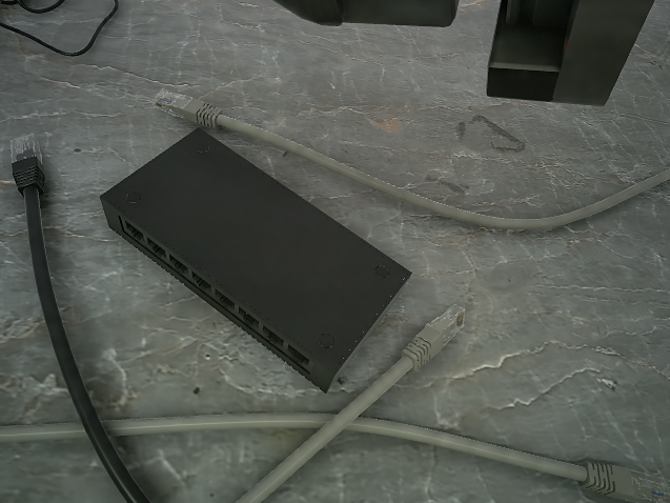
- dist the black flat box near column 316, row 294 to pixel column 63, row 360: 0.108 meters
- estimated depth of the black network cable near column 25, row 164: 0.266 meters
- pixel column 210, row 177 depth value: 0.265 meters
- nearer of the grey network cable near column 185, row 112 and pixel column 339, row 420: pixel column 339, row 420
